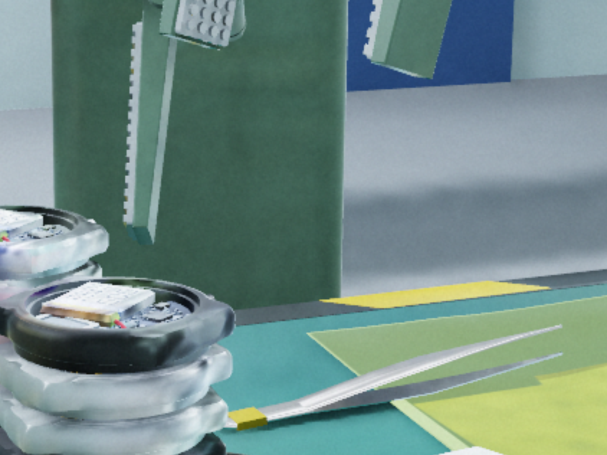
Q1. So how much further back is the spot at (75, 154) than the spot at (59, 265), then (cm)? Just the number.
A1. 44

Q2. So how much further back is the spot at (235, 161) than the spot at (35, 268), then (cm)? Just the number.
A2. 46

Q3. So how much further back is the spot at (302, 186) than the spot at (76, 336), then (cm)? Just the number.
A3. 53

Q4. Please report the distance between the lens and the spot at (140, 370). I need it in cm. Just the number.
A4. 37

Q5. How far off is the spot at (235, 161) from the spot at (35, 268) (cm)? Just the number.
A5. 46

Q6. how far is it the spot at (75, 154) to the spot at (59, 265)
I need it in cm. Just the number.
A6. 45

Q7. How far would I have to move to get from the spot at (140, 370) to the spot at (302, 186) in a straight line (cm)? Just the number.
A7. 53

